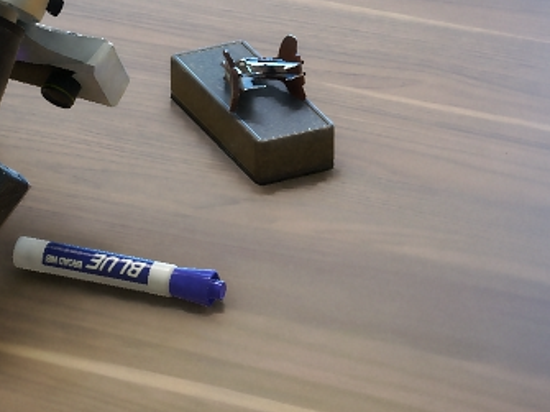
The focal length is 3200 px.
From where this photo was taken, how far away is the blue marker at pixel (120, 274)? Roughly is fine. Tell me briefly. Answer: 1.7m, roughly.
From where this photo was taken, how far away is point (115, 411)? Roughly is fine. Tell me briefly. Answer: 1.6m, roughly.
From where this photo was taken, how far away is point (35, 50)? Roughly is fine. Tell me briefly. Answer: 1.7m, roughly.
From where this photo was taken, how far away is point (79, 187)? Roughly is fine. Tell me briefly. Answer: 1.8m, roughly.
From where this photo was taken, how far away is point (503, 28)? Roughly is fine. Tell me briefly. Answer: 2.0m, roughly.
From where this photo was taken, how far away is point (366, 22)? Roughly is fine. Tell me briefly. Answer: 2.0m, roughly.
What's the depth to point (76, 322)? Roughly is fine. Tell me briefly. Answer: Close to 1.7m.
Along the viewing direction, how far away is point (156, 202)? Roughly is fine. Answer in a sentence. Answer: Point (156, 202) sits about 1.8m away.
